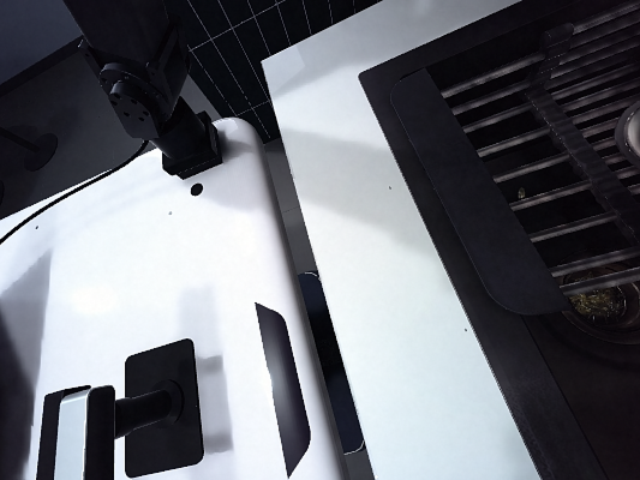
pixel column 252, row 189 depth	324 mm
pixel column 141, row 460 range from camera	243 mm
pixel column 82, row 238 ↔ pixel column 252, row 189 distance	262 mm
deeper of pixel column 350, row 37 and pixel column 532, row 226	Pixel column 532, row 226
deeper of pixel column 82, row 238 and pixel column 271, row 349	Pixel column 82, row 238
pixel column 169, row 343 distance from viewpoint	274 mm
